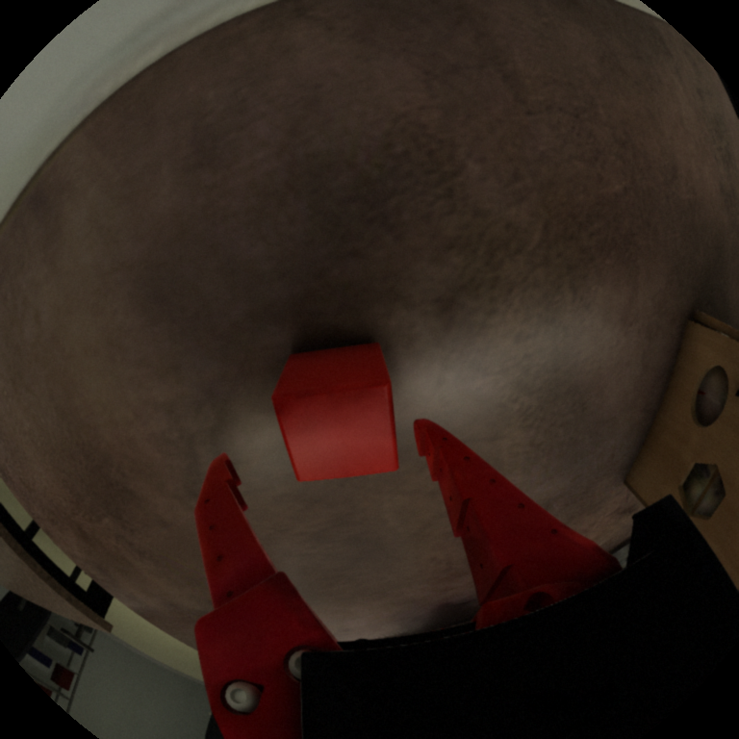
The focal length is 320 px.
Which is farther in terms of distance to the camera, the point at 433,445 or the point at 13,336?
the point at 13,336

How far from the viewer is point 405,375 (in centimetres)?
13.6

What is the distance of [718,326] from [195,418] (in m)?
0.316

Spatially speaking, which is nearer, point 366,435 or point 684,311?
point 366,435

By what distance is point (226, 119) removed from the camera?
0.088 metres

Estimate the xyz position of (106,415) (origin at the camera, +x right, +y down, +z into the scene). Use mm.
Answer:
(-149, 26, 134)

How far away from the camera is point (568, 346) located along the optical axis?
136 mm

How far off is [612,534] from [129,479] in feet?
1.368

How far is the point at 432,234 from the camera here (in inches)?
4.46

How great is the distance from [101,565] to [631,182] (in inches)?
20.79

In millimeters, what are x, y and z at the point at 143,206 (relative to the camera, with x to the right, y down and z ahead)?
(-96, -70, 98)

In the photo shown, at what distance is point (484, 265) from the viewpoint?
119mm

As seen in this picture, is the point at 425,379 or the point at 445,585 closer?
the point at 425,379

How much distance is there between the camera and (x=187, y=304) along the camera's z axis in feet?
0.383

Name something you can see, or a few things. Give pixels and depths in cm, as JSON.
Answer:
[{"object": "red cube", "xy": [346, 403], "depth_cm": 9.5}]

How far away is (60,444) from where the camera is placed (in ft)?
0.461

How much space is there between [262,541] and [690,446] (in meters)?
0.292

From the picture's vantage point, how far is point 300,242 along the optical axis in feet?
0.366
